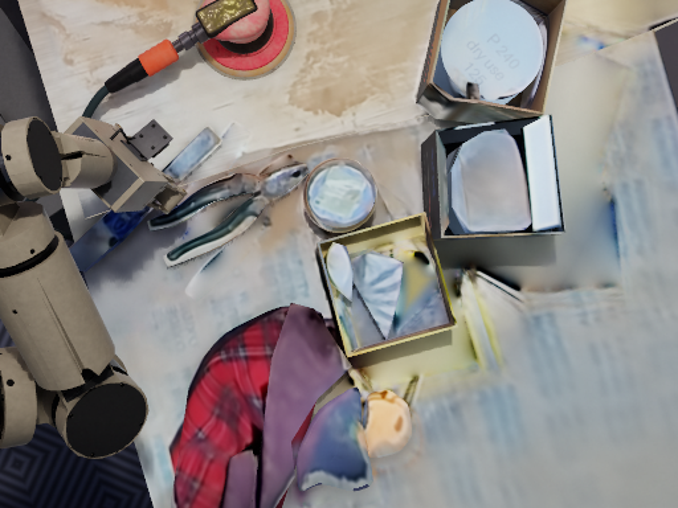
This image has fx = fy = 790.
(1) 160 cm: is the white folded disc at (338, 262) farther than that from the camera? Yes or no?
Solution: no
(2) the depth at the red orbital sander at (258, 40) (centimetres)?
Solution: 91.5
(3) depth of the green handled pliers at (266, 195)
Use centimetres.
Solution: 94.6
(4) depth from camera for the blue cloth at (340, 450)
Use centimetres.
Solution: 92.2
